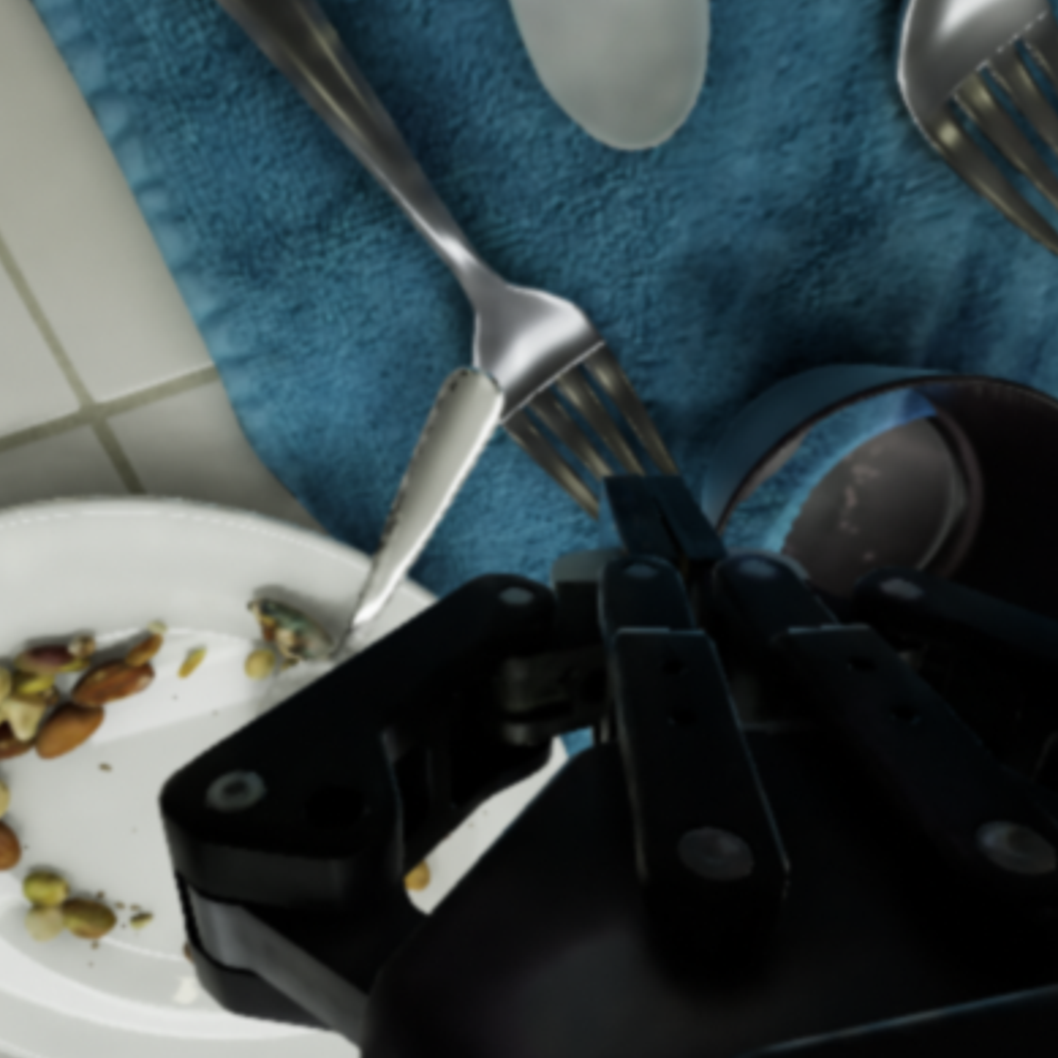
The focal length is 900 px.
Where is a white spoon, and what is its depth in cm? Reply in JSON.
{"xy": [588, 39], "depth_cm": 17.2}
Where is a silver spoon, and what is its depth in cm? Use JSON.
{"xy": [455, 409], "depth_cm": 18.0}
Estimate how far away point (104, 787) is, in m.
0.25
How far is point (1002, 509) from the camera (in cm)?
21.4
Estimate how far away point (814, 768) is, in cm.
9.4
